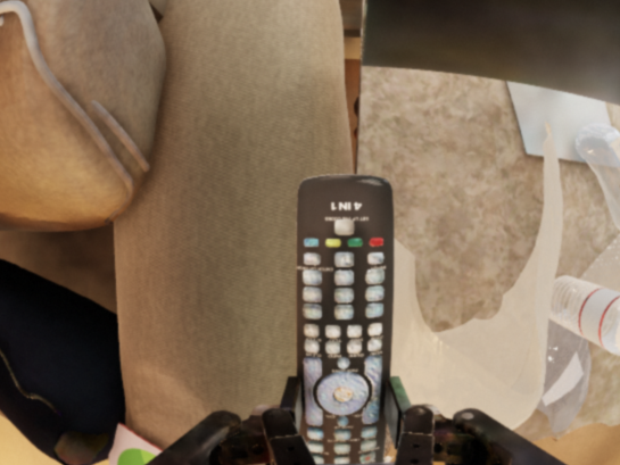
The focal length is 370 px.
### my fingertips and the clear plastic bag located at (x=590, y=142): how far apart? Use a full sentence.
The clear plastic bag located at (x=590, y=142) lies roughly 439 millimetres from the fingertips.

### From the jaws, how far left or right is the clear plastic water bottle located at (x=603, y=315)? Use a full sentence.
Seen from the wrist camera, the clear plastic water bottle located at (x=603, y=315) is offset from the fingertips by 272 millimetres to the right.

### how far in front of the tool tip is the clear plastic water bottle located at (x=603, y=315), along the approach
Use a full sentence.
Depth-wise, along the approach, the clear plastic water bottle located at (x=603, y=315) lies in front of the fingers by 113 millimetres.

